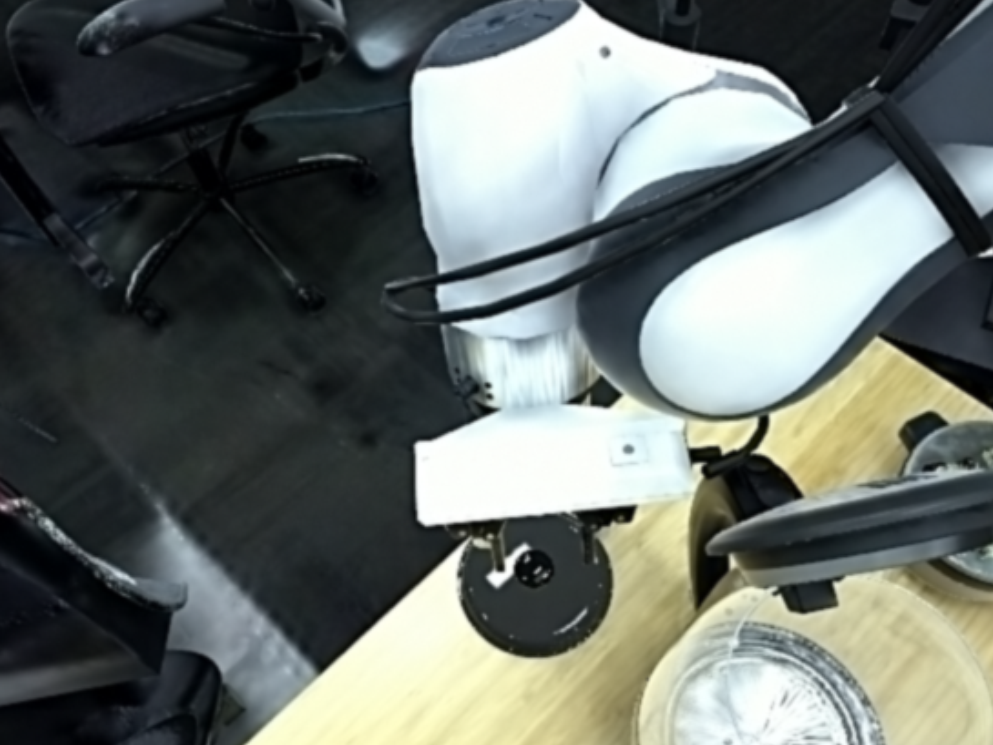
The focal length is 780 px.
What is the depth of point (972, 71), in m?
0.215
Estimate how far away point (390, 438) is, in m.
1.584
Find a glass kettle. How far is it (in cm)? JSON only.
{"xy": [789, 671], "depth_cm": 52.8}
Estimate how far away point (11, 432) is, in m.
1.683
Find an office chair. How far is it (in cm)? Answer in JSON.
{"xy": [101, 51], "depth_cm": 109.3}
